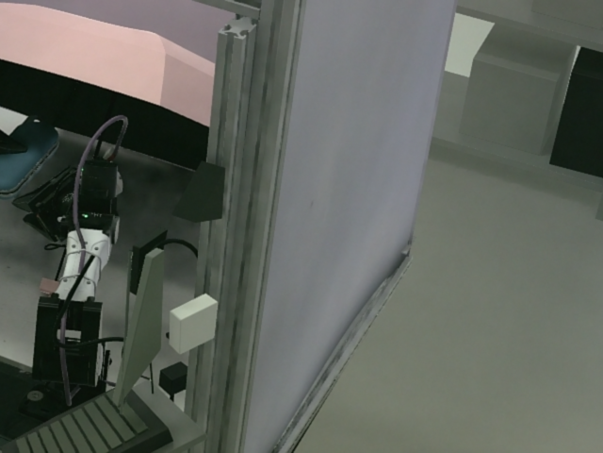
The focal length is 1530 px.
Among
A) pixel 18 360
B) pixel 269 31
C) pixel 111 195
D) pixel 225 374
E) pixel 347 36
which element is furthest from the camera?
pixel 18 360

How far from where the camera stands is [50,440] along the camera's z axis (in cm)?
192.6

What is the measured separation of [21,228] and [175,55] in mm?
586

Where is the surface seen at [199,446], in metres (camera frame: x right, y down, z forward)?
(-0.134, 0.289, 2.009)

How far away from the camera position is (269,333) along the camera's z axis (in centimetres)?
226.7

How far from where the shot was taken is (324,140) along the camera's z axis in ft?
7.243

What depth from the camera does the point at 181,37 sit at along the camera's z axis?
3034mm

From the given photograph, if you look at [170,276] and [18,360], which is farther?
[170,276]

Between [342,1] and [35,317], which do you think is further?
[35,317]

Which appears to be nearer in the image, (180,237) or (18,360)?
(18,360)

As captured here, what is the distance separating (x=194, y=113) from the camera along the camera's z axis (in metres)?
2.489

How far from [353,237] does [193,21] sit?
0.644 m

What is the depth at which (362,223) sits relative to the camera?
8.683 ft

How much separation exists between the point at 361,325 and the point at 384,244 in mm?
158

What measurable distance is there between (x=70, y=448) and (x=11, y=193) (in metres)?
0.808

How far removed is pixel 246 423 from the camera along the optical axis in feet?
6.750

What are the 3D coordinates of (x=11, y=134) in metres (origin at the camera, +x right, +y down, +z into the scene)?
(-0.513, -0.163, 2.714)

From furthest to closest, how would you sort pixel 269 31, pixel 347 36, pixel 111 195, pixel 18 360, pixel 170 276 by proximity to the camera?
pixel 170 276 > pixel 18 360 > pixel 111 195 > pixel 347 36 > pixel 269 31

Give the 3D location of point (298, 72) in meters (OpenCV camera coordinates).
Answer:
(-0.004, -0.199, 1.974)

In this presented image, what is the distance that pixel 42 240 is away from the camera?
9.583 ft

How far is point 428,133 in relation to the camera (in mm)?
2918

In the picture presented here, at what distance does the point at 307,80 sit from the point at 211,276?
330 millimetres

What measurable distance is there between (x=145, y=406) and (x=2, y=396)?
2.239ft
